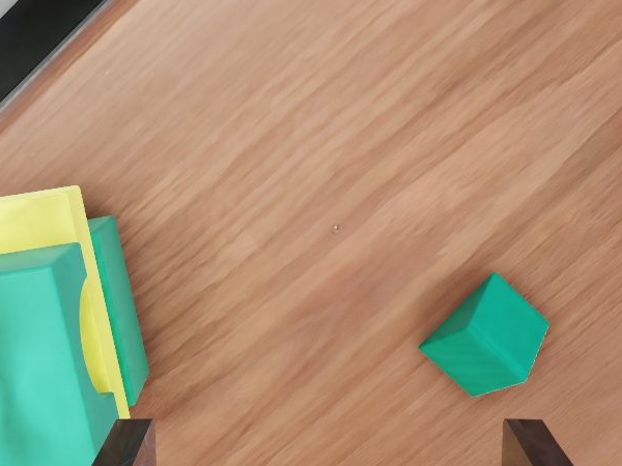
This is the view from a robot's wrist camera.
Determine the additional camera distance of the green arch block @ <45, 425> over the surface at <125, 452>. About 3.0 inches
Could you work out the distance between the green rectangular block @ <132, 363> and the surface at <23, 290>? About 2.7 inches
Report the depth difference of the surface at <239, 181> with respect to the surface at <23, 290>. About 2.8 inches
